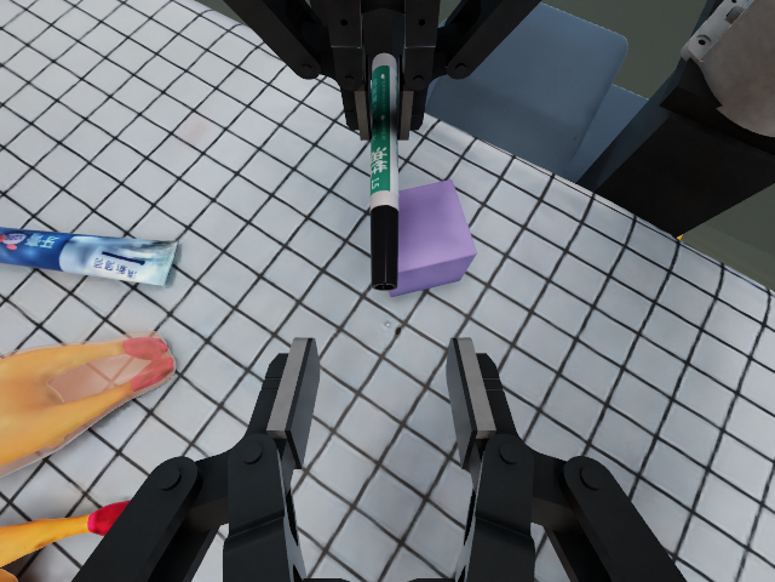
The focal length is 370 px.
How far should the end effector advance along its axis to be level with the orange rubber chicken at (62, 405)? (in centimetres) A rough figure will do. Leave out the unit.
7
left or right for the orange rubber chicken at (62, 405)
left
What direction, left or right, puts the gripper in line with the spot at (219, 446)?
left
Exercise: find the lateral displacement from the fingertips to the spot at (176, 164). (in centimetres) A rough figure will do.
left: 22
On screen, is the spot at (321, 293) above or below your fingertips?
above
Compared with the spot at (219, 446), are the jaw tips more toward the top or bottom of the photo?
top
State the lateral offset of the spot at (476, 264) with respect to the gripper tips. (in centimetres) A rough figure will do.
right: 9
